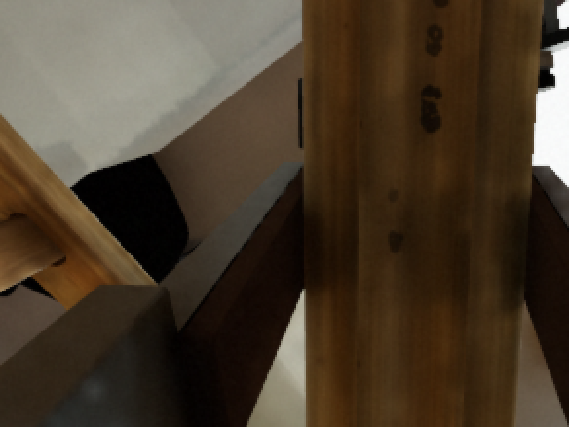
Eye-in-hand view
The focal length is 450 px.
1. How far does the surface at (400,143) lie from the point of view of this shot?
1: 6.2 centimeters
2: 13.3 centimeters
1: 6.2 centimeters
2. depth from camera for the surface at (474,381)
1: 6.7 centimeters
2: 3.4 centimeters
1: 6.7 centimeters
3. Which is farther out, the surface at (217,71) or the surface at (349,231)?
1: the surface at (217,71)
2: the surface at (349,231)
1: the surface at (217,71)
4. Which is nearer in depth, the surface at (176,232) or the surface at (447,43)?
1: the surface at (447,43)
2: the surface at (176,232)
1: the surface at (447,43)
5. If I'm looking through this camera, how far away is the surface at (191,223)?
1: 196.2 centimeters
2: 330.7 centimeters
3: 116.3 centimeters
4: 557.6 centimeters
1: 196.2 centimeters
